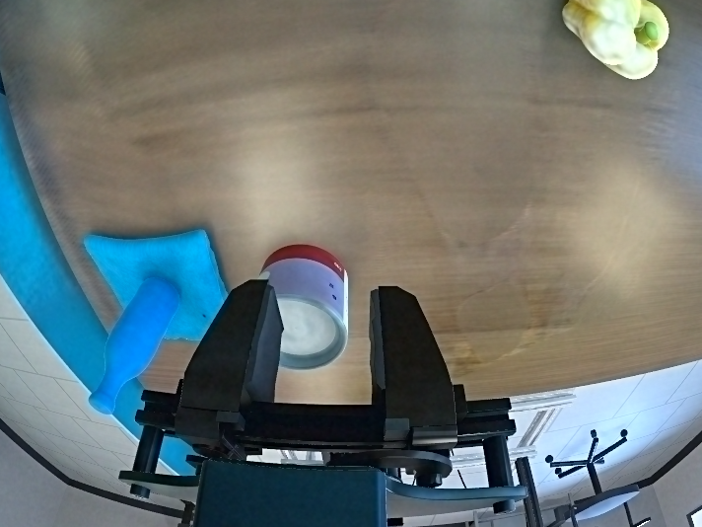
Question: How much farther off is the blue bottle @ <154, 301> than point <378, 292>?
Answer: 4.9in.

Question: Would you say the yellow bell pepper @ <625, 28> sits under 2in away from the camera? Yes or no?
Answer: No.

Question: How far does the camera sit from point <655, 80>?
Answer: 6.4in.

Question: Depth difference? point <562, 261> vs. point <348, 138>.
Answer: 1.8in.

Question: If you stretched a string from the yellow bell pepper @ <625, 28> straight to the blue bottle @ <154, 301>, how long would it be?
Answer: 12.6in.

